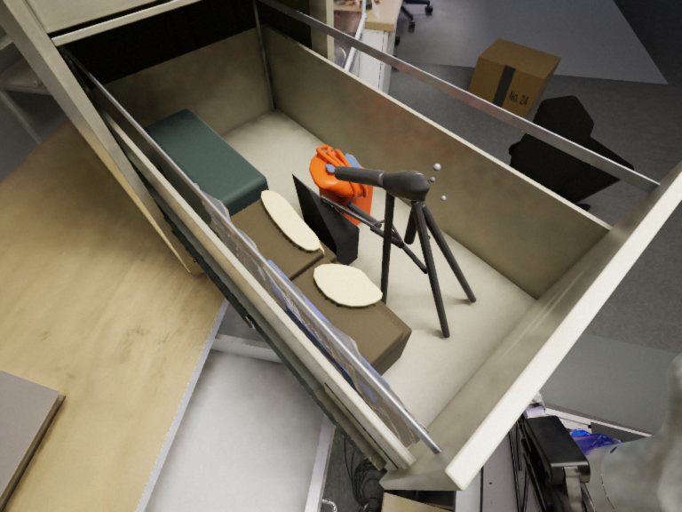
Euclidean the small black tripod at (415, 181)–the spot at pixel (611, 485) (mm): 465
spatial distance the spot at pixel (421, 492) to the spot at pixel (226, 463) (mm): 829
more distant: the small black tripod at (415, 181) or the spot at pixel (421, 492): spot at pixel (421, 492)
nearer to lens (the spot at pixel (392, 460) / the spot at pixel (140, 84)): spot at pixel (392, 460)
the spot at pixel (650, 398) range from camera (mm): 684
